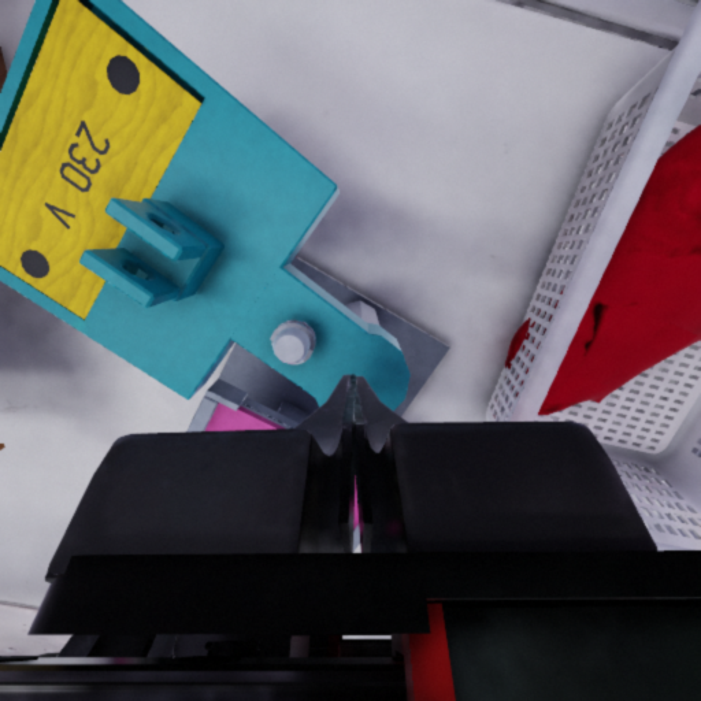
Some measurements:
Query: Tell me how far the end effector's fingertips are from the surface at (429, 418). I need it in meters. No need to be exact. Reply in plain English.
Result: Looks like 0.22 m.
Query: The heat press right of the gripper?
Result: no
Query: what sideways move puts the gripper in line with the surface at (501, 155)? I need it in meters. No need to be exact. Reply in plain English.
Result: 0.12 m to the right, roughly.
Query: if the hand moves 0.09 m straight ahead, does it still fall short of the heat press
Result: no
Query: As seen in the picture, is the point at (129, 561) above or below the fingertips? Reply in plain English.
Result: The point at (129, 561) appears below the fingertips in the picture.
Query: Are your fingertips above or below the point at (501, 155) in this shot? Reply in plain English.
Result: The fingertips appear below the point at (501, 155) in the shot.
